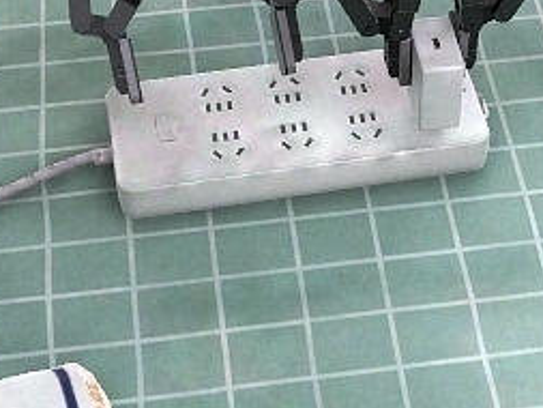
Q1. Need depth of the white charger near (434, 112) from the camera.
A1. The estimated depth of the white charger near (434, 112) from the camera is 86.5 cm.

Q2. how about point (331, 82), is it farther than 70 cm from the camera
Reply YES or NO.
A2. YES

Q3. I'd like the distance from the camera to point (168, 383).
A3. The distance from the camera to point (168, 383) is 82.2 cm.

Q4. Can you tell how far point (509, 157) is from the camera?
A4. Measured from the camera, point (509, 157) is 92.2 cm away.

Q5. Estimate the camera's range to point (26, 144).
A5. The distance between the lens and point (26, 144) is 94.4 cm.

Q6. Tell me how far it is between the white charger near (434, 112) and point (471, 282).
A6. Measured in 3D, the distance from the white charger near (434, 112) to point (471, 282) is 10.0 cm.

